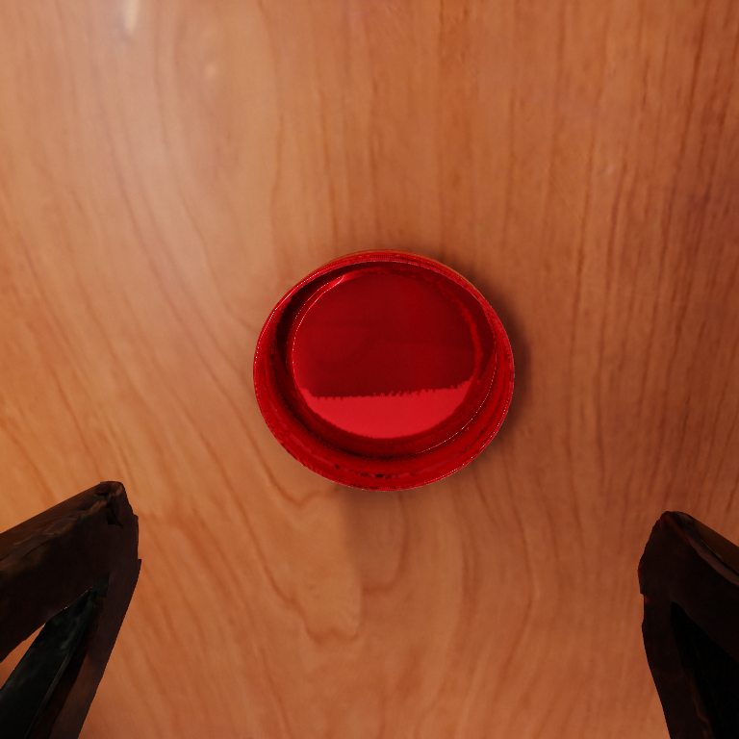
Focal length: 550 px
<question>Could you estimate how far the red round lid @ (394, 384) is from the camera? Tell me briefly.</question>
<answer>That's 15.0 centimetres.</answer>
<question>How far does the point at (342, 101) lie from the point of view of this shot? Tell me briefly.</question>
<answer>It's roughly 12.3 centimetres from the lens.</answer>
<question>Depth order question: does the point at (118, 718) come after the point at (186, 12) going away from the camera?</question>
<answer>Yep</answer>
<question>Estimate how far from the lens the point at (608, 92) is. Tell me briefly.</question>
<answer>It's roughly 12.0 centimetres from the lens.</answer>
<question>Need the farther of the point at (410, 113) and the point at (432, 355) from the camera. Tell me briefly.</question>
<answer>I think the point at (432, 355).</answer>
